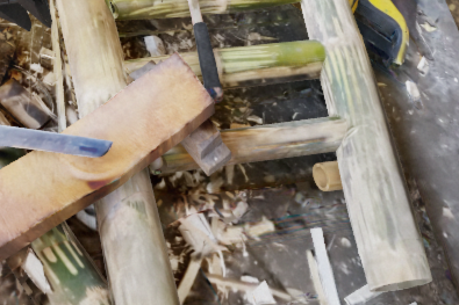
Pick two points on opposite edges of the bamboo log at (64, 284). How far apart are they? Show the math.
Real span ≈ 11.0 cm
Edge pixels: (35, 304), (95, 264)
Span in pixels = √((95 - 35)² + (304 - 264)²) = 72 px
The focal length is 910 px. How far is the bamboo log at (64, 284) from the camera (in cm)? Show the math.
Distance = focal length · real span / span in pixels = 910 · 11.0 / 72 = 139.0 cm
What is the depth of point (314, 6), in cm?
171.7
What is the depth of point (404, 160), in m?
1.717
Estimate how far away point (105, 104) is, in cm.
142.4
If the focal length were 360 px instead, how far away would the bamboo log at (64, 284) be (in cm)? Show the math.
Distance = focal length · real span / span in pixels = 360 · 11.0 / 72 = 55.0 cm
